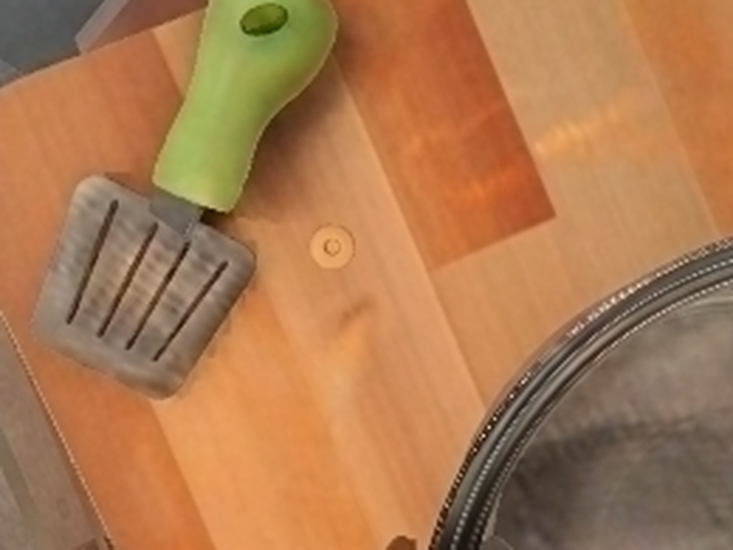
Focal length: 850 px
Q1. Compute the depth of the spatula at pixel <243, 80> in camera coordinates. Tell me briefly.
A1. 148 mm.

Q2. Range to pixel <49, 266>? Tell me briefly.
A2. It's about 166 mm away.

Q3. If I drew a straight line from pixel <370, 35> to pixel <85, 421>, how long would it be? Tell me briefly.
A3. It's about 94 mm.

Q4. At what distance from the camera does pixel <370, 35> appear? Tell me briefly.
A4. Roughly 169 mm from the viewpoint.

